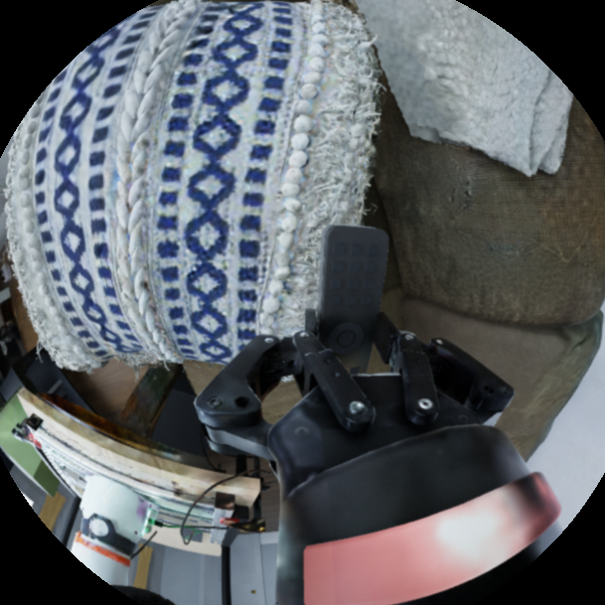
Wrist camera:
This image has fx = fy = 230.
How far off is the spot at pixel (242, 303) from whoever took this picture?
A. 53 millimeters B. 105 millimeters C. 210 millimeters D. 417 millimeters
C. 210 millimeters
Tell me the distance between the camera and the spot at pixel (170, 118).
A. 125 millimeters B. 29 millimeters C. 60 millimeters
A. 125 millimeters
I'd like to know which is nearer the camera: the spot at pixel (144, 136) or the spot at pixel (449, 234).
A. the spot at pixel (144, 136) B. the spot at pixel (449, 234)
A. the spot at pixel (144, 136)
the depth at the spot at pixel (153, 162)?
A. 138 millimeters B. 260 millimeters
A. 138 millimeters
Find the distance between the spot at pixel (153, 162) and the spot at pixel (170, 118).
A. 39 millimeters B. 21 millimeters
A. 39 millimeters
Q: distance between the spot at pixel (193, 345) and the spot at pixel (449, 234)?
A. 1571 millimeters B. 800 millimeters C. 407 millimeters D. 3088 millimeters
C. 407 millimeters
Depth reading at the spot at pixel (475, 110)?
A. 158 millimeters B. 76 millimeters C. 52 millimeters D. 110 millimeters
A. 158 millimeters
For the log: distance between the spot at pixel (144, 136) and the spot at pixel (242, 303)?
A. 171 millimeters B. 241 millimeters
A. 171 millimeters
